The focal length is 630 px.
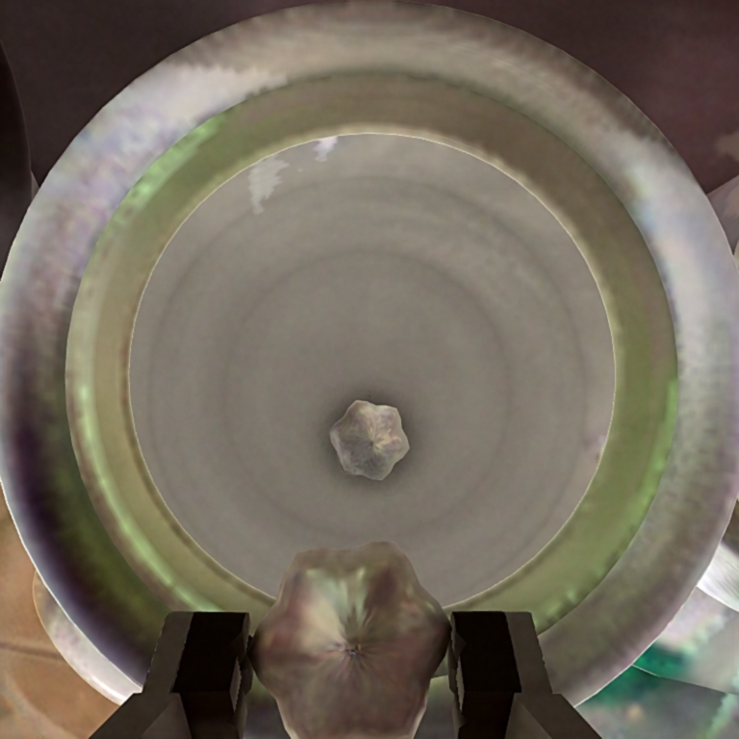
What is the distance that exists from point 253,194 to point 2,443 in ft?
0.562

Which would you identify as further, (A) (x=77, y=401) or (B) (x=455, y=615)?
(A) (x=77, y=401)

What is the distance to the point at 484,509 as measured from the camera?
313 mm

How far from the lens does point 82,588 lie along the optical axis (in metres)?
0.158

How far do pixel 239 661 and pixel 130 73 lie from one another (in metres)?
0.337

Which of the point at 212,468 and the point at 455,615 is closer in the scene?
the point at 455,615

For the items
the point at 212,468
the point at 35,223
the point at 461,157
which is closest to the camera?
the point at 35,223

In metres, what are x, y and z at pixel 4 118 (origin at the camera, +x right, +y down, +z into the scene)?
(-0.130, -0.089, 0.225)

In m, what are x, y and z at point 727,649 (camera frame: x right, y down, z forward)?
(0.186, 0.145, 0.327)

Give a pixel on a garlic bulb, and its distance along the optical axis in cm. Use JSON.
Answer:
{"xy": [330, 672], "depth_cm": 10.0}

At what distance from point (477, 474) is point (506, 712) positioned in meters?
0.216

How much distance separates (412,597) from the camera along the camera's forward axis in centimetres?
11.4

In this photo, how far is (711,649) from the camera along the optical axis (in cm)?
32.7

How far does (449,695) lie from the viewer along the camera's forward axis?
0.535 feet

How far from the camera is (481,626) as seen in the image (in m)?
0.113

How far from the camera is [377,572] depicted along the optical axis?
0.367 feet

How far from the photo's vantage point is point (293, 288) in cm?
32.7

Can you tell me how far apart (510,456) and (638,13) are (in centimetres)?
25.5
